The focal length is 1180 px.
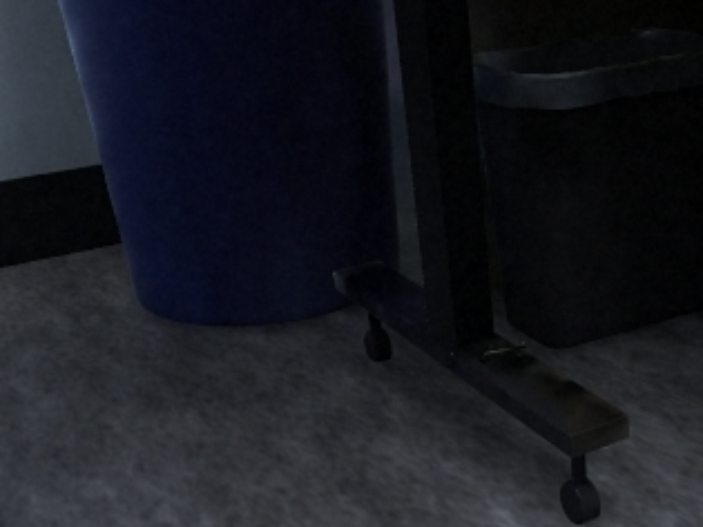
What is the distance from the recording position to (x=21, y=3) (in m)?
2.15

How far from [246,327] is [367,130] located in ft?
1.13

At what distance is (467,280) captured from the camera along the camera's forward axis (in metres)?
1.30

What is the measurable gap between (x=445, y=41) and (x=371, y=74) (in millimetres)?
584

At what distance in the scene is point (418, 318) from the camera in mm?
1433

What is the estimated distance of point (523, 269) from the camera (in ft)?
5.29

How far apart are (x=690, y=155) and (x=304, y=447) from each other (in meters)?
0.65

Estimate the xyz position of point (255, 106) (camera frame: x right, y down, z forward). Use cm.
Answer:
(-12.7, -21.3, 170.1)

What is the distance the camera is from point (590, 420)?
3.658ft

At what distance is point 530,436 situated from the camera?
137.4 centimetres

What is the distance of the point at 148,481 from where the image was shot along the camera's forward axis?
138.7 centimetres

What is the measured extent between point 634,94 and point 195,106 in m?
0.60

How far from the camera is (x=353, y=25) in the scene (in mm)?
1746

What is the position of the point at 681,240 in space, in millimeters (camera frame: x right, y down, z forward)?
(461, -36, 1620)
